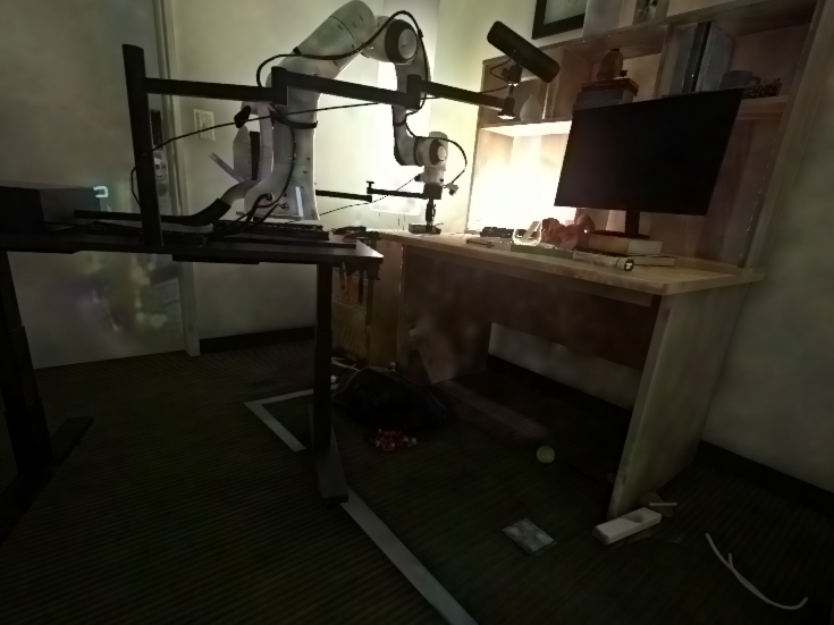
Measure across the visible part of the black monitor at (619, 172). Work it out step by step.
True span ≈ 52.9 cm
Opposite edges: (558, 181), (723, 159)
Apparent span = √((723 - 558)² + (181 - 159)²) = 166 px
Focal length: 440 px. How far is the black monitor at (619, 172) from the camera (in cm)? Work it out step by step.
Depth = focal length · true span / apparent span = 440 · 52.9 / 166 = 140.2 cm
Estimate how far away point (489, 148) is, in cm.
213.3
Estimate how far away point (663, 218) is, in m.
1.713
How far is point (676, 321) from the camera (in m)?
1.207
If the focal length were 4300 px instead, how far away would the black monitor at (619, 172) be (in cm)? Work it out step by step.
Depth = focal length · true span / apparent span = 4300 · 52.9 / 166 = 1370.3 cm
